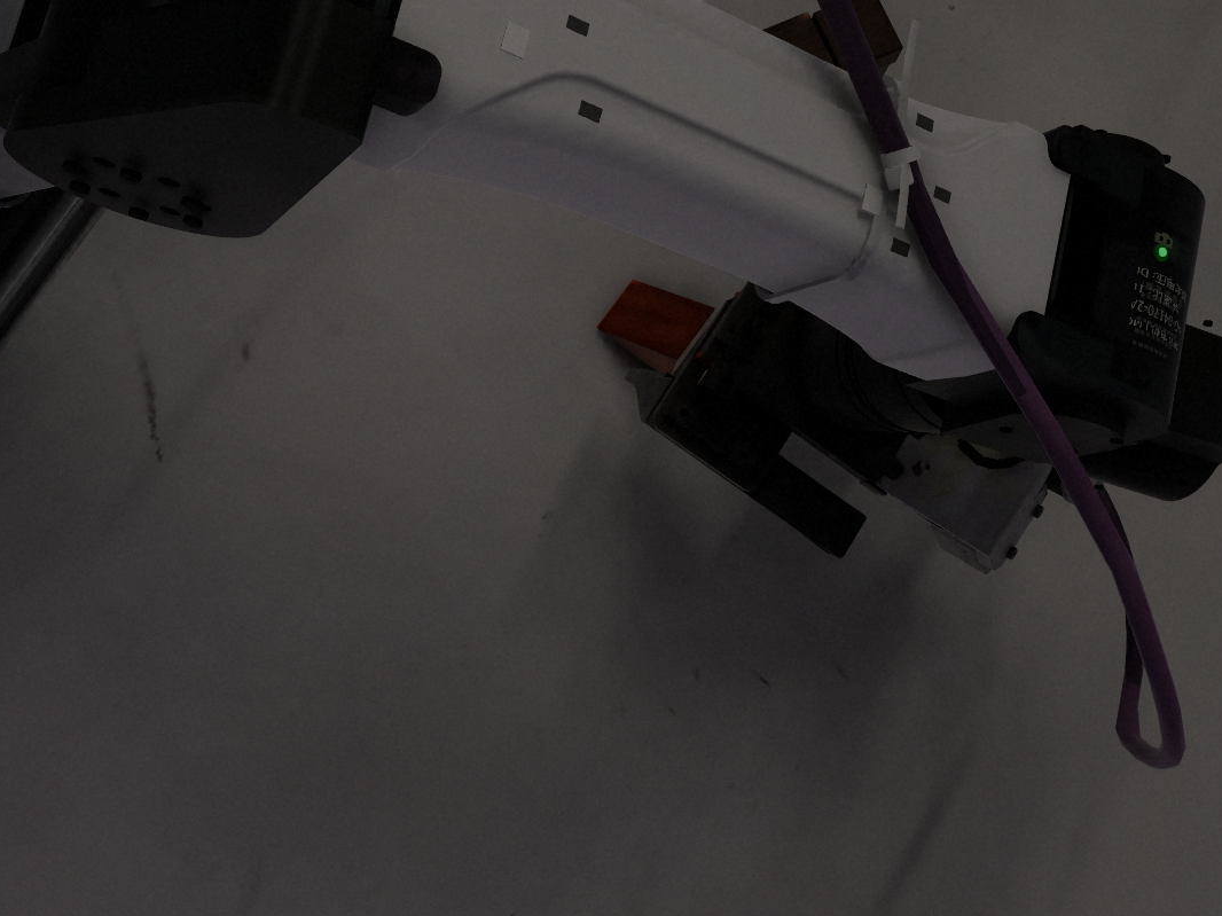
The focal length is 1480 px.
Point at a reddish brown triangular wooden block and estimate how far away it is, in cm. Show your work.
Position in the image: (668, 338)
Edges: (632, 353), (675, 293)
Span in the image = sqrt((675 - 632)^2 + (353 - 293)^2) = 74 px
True span: about 3.5 cm
Distance = focal length * true span / span in the image = 1480 * 3.5 / 74 = 70.0 cm
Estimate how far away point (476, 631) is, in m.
0.673
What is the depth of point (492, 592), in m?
0.677
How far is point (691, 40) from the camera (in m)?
0.336
